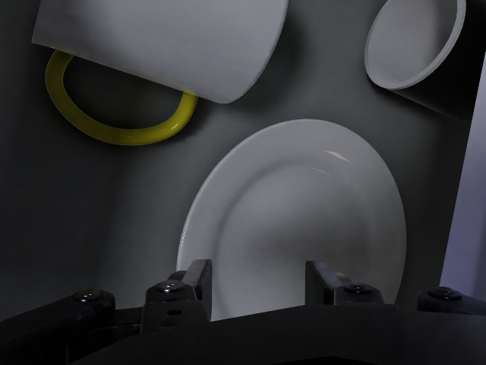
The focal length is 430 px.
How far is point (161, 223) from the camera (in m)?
0.259
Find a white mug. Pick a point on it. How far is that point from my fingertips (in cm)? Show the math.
Where the fingertips would meet: at (257, 288), depth ≈ 15.4 cm
White mug: at (183, 46), depth ≈ 18.5 cm
Ahead = object depth − fingertip depth = 18.5 − 15.4 = 3.1 cm
Right of the fingertips ≈ -3.1 cm
Down from the fingertips ≈ -9.7 cm
Distance = √(ahead² + right² + down²) = √(3.1² + (-3.1)² + (-9.7)²) = 10.6 cm
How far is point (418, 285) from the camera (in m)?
0.375
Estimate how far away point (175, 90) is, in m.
0.257
